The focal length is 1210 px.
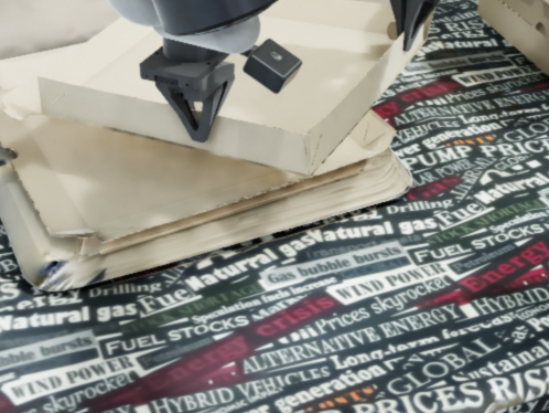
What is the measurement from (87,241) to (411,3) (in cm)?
43.9

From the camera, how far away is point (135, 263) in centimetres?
128.4

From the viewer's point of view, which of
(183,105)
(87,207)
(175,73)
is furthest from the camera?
(87,207)

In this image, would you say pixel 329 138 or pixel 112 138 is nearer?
pixel 329 138

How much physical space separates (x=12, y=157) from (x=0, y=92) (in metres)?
0.15

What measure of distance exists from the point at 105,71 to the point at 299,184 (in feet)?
0.88

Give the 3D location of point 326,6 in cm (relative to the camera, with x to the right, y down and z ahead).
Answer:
(6.5, -24.7, 150.1)

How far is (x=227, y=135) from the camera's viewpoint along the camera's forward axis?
1.22m

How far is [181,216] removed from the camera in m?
1.28

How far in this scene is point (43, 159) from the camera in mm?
1397

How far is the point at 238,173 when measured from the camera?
4.478 ft

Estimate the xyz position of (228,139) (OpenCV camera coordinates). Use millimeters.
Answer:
(-46, -67, 1221)

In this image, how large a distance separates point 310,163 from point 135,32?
403mm

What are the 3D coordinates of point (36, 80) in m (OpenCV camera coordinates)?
(-0.267, -0.142, 1.365)

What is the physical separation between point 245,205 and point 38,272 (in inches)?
9.22

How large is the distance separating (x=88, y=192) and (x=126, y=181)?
0.146 feet

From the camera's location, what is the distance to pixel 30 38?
5.269 ft

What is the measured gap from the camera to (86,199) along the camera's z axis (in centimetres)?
133.1

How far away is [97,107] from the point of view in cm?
128.3

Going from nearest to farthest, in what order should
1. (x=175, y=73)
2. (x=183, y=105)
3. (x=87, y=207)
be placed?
(x=175, y=73), (x=183, y=105), (x=87, y=207)

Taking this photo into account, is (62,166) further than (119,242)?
Yes

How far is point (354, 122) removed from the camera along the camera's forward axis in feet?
4.17

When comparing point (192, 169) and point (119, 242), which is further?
point (192, 169)
